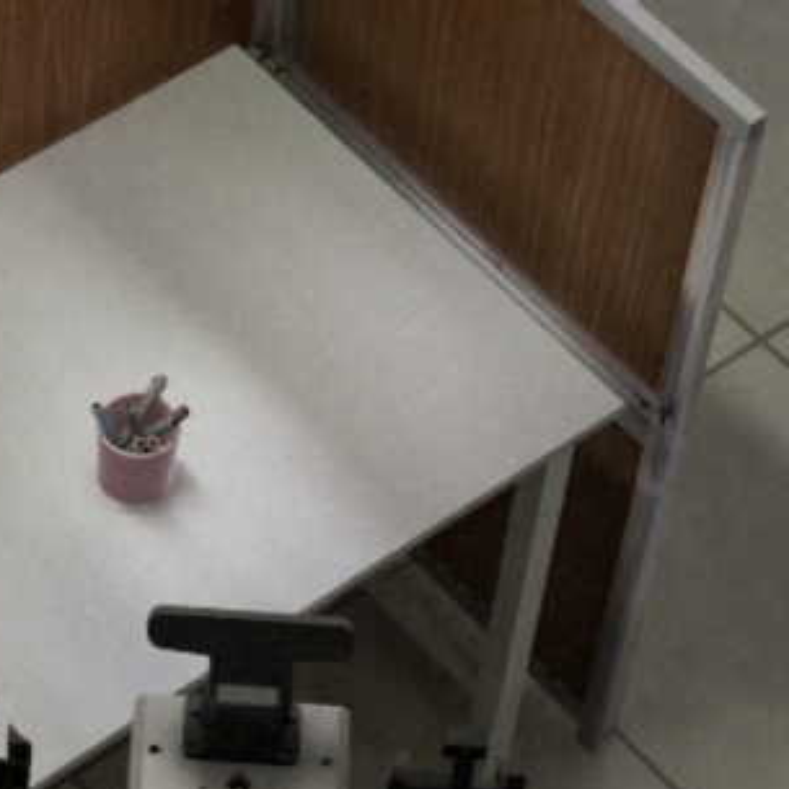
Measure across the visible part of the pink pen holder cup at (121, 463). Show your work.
Real span ≈ 8.5 cm
Edges: (95, 462), (172, 465)
Span in pixels = √((172 − 95)² + (465 − 462)²) = 77 px
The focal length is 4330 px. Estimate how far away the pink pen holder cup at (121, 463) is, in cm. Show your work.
Distance from the camera = focal length × real span / span in pixels = 4330 × 8.5 / 77 = 478.0 cm
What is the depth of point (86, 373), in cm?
493.1
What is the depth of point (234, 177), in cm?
512.0
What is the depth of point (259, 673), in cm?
363.9
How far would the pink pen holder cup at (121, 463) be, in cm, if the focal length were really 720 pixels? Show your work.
Distance from the camera = focal length × real span / span in pixels = 720 × 8.5 / 77 = 79.5 cm
